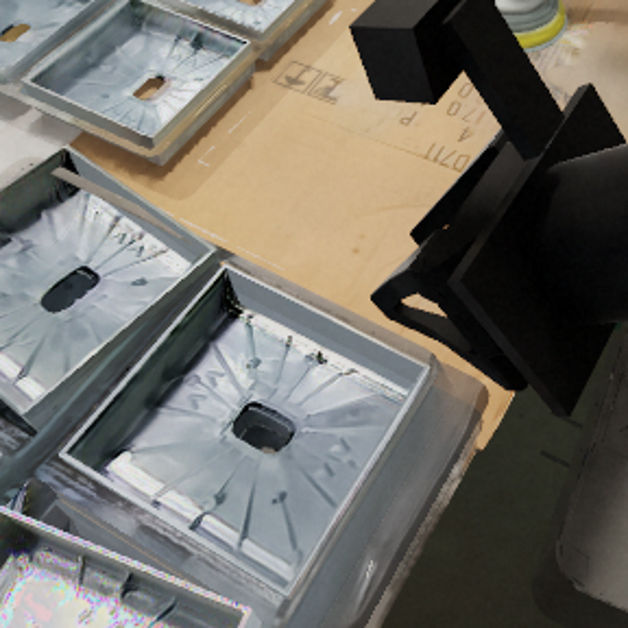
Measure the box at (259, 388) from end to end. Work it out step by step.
Physical size ≈ 13.4 cm
Edge pixels: (173, 529), (311, 305)
Apparent size = √((311 - 173)² + (529 - 305)²) = 263 px
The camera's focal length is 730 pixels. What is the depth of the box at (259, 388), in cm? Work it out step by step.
Depth = focal length · physical size / apparent size = 730 · 13.4 / 263 = 37.2 cm
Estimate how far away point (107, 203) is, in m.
0.465
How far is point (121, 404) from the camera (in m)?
0.374
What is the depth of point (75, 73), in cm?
62.7
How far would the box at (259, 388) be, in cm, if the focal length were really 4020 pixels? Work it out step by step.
Depth = focal length · physical size / apparent size = 4020 · 13.4 / 263 = 204.8 cm
